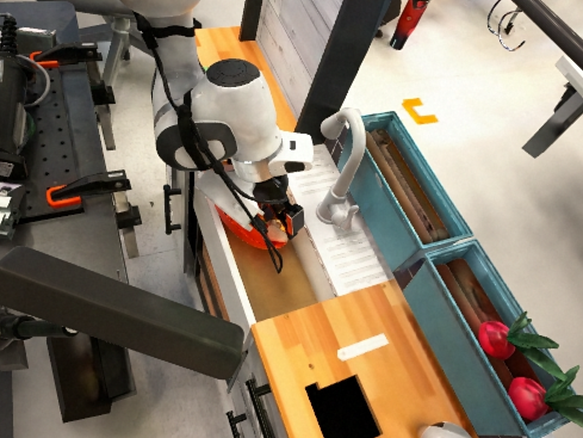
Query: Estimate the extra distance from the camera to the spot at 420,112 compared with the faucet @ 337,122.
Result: 124.3 cm.
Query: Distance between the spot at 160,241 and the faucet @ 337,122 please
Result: 83.5 cm.
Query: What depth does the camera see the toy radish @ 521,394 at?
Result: 56.1 cm.
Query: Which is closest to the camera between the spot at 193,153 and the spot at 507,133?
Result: The spot at 193,153.
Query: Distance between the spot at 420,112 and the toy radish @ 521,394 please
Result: 160.5 cm.
